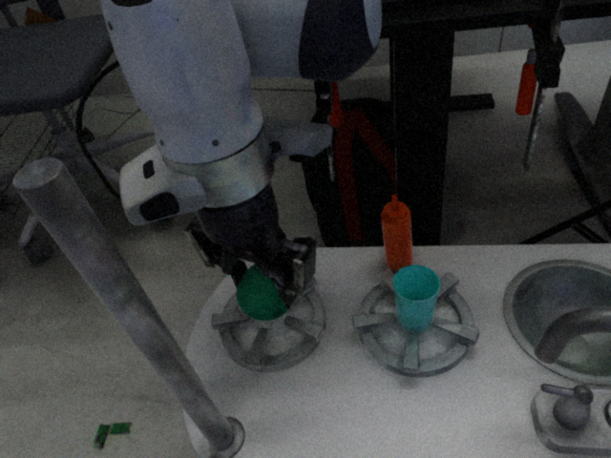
Prompt: depth check: the teal cup @ (421, 296) vs the faucet handle @ (578, 407), which is farther
Response: the teal cup

Prompt: Of the orange bottle @ (402, 241) and pixel (80, 56), which lies nearer to the camera?
Response: the orange bottle @ (402, 241)

Prompt: At what distance from the camera does the sink faucet @ (545, 354) appear? No need to be exact.
Response: around 16 in

Prompt: Tell me how far it is between the orange bottle @ (402, 241) and the faucet handle @ (578, 407). No need to be exact.
Response: around 10 in

